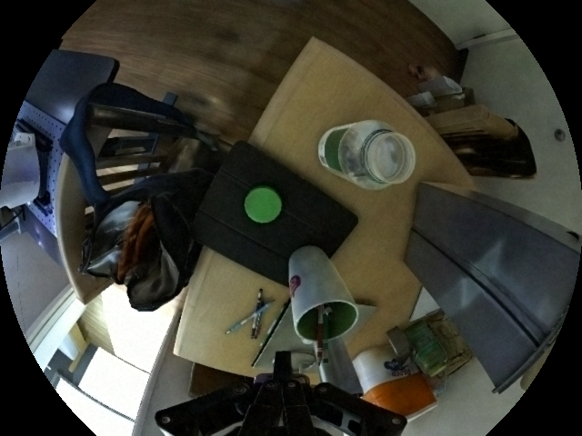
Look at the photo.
[INFO] the white mug located at column 308, row 273 to the backpack located at column 155, row 209 straight line: 25.6cm
[INFO] the jar located at column 351, row 150 to the gray tall bin located at column 473, row 262 straight line: 24.8cm
[INFO] the spot at pixel column 337, row 371 to the black tablet case located at column 321, row 218 straight line: 30.6cm
[INFO] the spot at pixel column 113, row 197 to the spot at pixel column 382, row 354 straight line: 81.0cm
[INFO] the spot at pixel column 263, row 39 to the spot at pixel column 370, row 222 straight line: 112.3cm
[INFO] the spot at pixel column 131, row 276 to the spot at pixel column 78, row 205 straight line: 20.1cm
